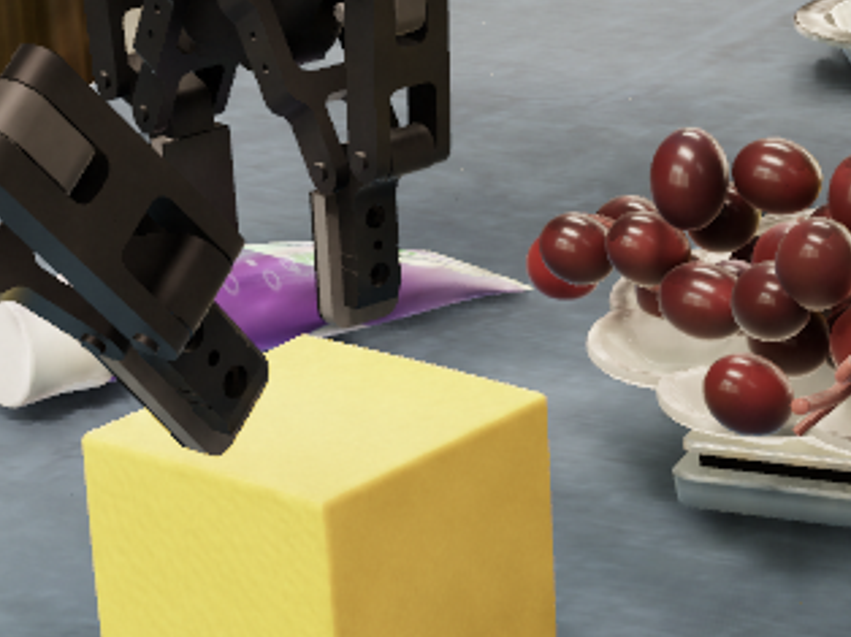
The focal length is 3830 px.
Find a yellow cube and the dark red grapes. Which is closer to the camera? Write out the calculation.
Yellow cube: pixel (424, 494), depth ≈ 77.5 cm
Dark red grapes: pixel (844, 304), depth ≈ 89.6 cm
Depths: 77.5 < 89.6
Closer to the camera: yellow cube
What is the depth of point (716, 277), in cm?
89.6
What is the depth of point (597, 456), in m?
0.95
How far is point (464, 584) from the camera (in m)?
0.79
